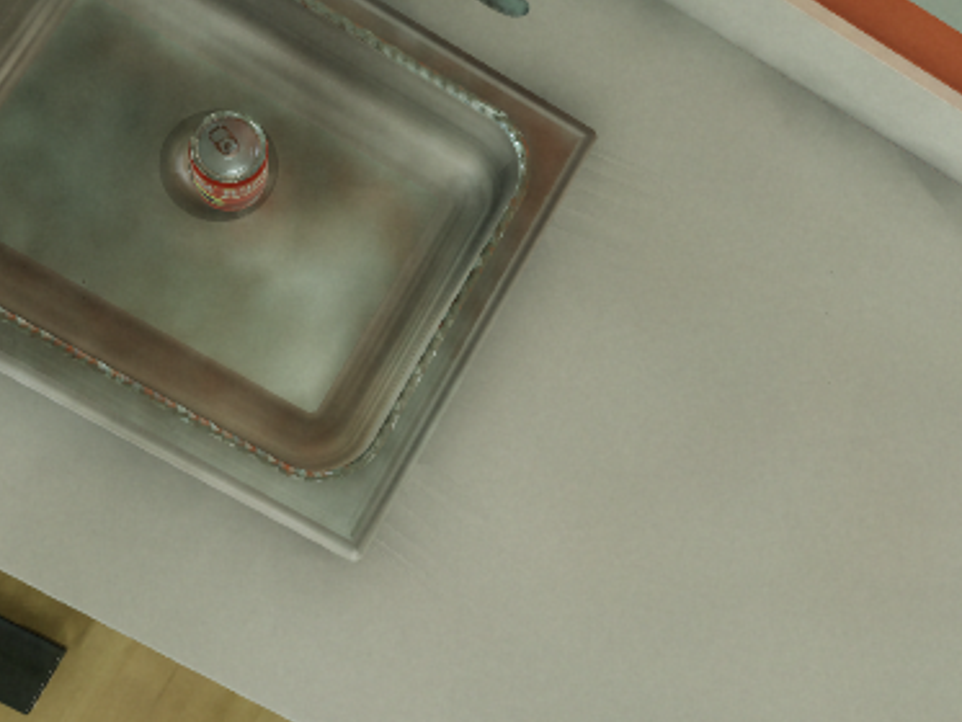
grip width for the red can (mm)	54
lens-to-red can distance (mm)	1003
